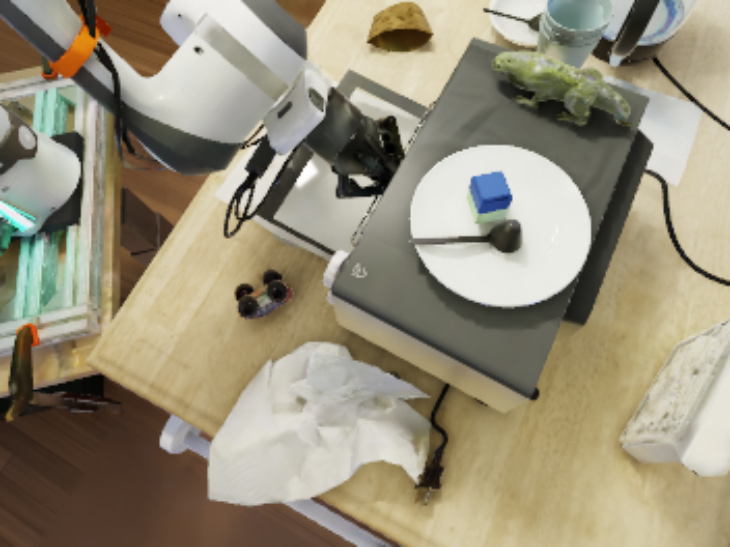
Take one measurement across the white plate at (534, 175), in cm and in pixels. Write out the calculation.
Actual size ≈ 17.3 cm
Opposite edges: (411, 225), (590, 225)
Size in pixels = 590 − 411 = 179 px
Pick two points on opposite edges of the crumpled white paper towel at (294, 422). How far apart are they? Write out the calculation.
Actual size ≈ 23.1 cm
Opposite edges: (220, 430), (412, 410)
Size in pixels = √((412 − 220)² + (430 − 410)²) = 193 px
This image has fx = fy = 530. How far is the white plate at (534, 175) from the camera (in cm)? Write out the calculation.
Depth = focal length × actual size ÷ size in pixels = 530 × 17.3 ÷ 179 = 51.2 cm
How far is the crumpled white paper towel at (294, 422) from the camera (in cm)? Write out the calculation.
Depth = focal length × actual size ÷ size in pixels = 530 × 23.1 ÷ 193 = 63.4 cm
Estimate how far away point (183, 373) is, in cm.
70.2
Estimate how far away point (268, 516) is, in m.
1.406
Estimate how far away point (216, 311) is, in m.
0.735
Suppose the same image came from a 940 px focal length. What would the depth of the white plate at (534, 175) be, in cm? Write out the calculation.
Depth = focal length × actual size ÷ size in pixels = 940 × 17.3 ÷ 179 = 90.8 cm
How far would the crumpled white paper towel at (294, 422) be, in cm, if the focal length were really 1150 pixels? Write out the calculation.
Depth = focal length × actual size ÷ size in pixels = 1150 × 23.1 ÷ 193 = 137.6 cm
